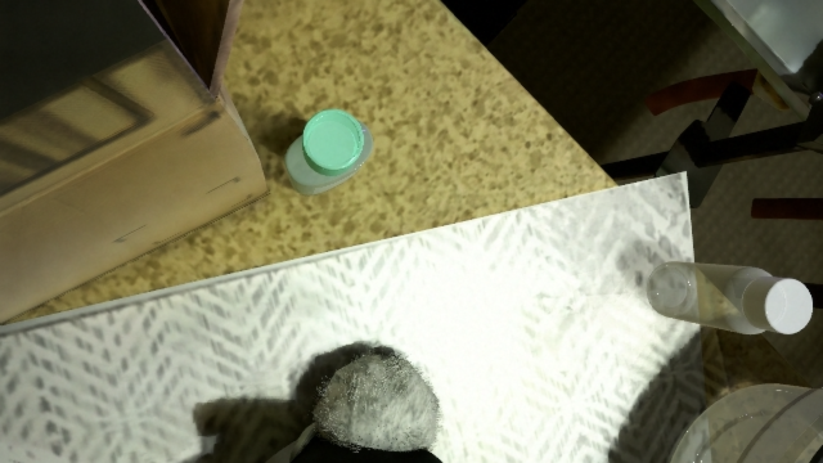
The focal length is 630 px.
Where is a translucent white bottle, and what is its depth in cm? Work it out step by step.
Pixel: (695, 288)
Edge pixels: (703, 325), (711, 263)
Apparent span = √((711 − 703)² + (325 − 263)²) = 63 px
Physical span ≈ 3.3 cm
Distance = focal length × physical span ÷ apparent span = 630 × 3.3 ÷ 63 = 33.0 cm
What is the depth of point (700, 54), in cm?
134.6
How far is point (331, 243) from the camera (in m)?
0.343
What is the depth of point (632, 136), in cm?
131.5
